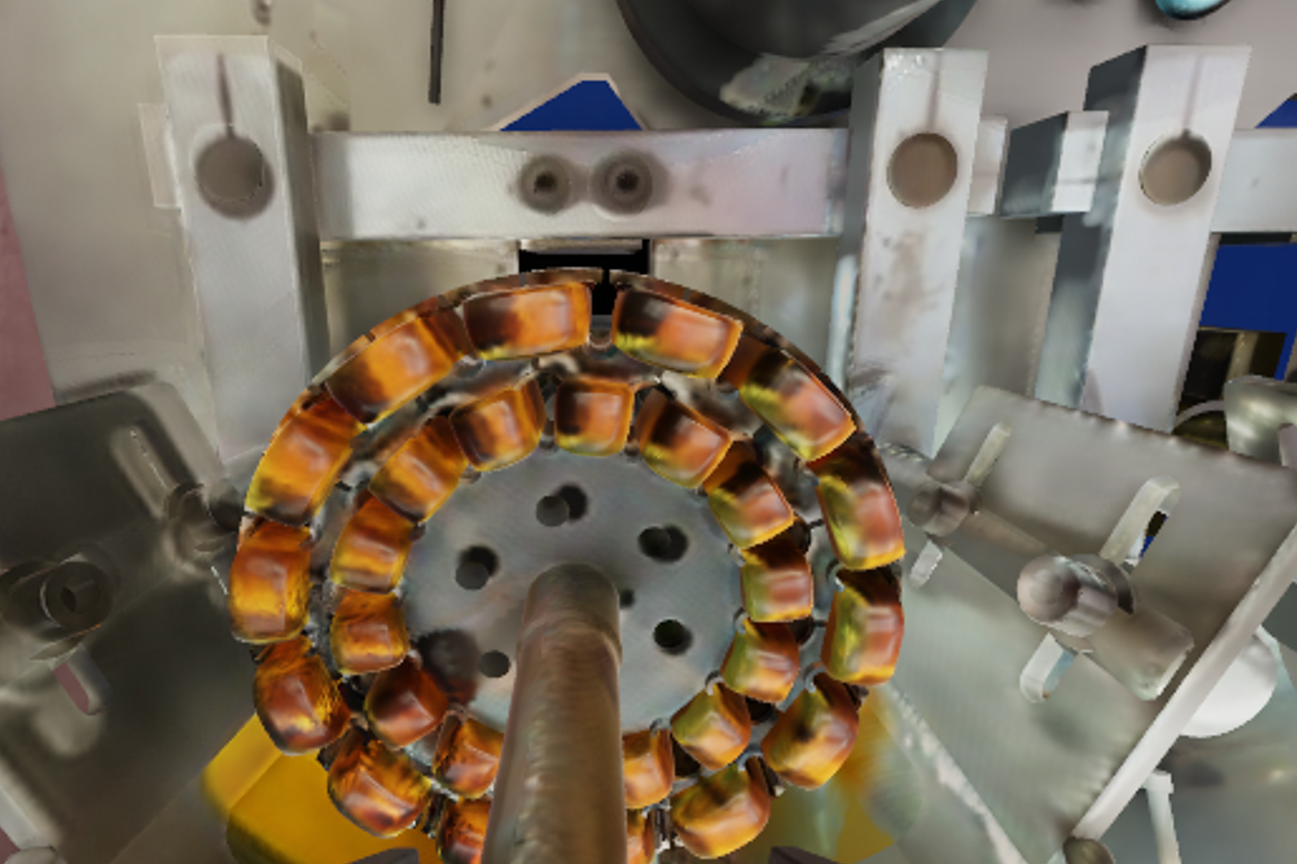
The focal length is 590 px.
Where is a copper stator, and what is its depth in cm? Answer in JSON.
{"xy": [580, 598], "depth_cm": 10.4}
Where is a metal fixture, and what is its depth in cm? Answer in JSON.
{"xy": [1121, 341], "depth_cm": 18.2}
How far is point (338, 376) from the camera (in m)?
0.098
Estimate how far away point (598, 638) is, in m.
0.096
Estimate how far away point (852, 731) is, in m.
0.118
